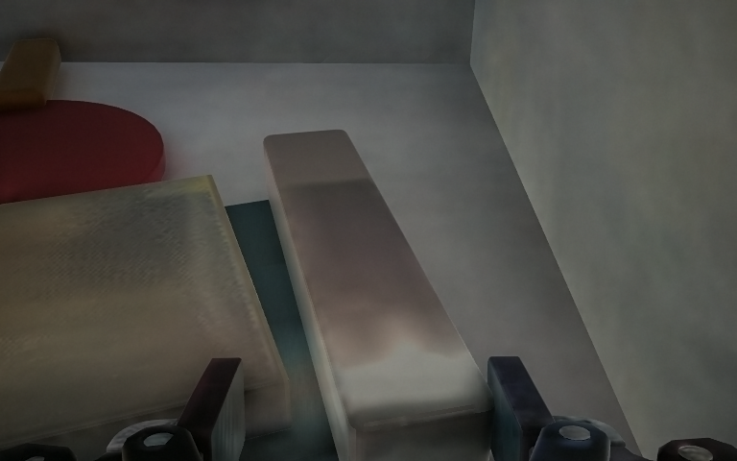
Of the long grey box at column 374, row 393 and pixel column 576, row 192, which sits deeper in the scene? Answer in a sentence.
As for the long grey box at column 374, row 393 and pixel column 576, row 192, the farther away is pixel column 576, row 192.
Depth of pixel column 241, row 387 from the viewer, in cm? Answer in a sentence.
Measured from the camera, pixel column 241, row 387 is 16.3 cm away.
Tell me the distance between the camera and pixel column 627, row 227. I need it in cm. Answer in a sentence.
Pixel column 627, row 227 appears at a camera distance of 20.7 cm.
Distance, pixel column 623, row 171 to the long grey box at column 374, row 393, in cm? Answer in a sentence.
The direct distance between pixel column 623, row 171 and the long grey box at column 374, row 393 works out to 10.5 cm.
Give me the depth of pixel column 646, row 443. I need it in cm. Answer in a sentence.
Seen from the camera, pixel column 646, row 443 lies at a depth of 19.3 cm.
What depth does the camera see pixel column 388, row 290 at, in cm? Answer in a sentence.
The distance from the camera to pixel column 388, row 290 is 19.2 cm.
Is pixel column 623, row 171 more than 30 cm from where the picture was taken? Yes or no?
no
In three-dimensional space, how far apart are pixel column 241, row 387 and pixel column 388, row 290, in cm? Answer in a sentence.
distance from pixel column 241, row 387 to pixel column 388, row 290 is roughly 4.9 cm
